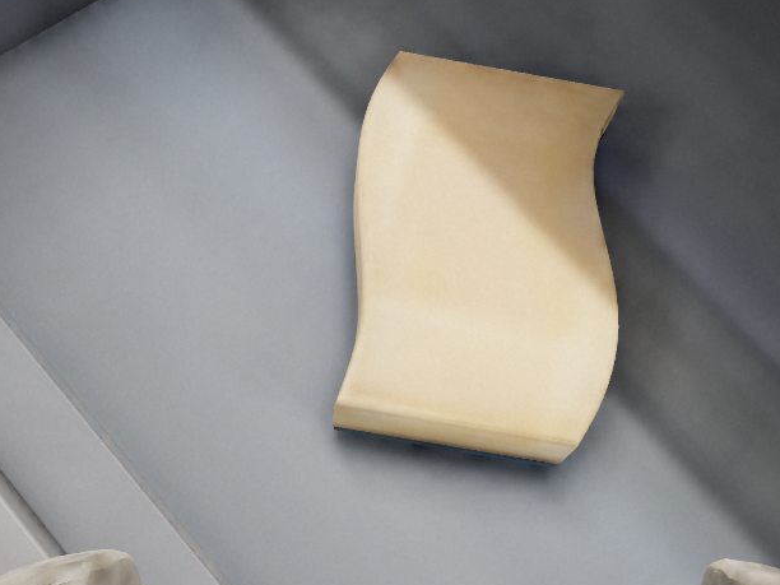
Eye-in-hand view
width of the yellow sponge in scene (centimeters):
7.4
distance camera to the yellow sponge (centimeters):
26.7
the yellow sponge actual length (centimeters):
11.7
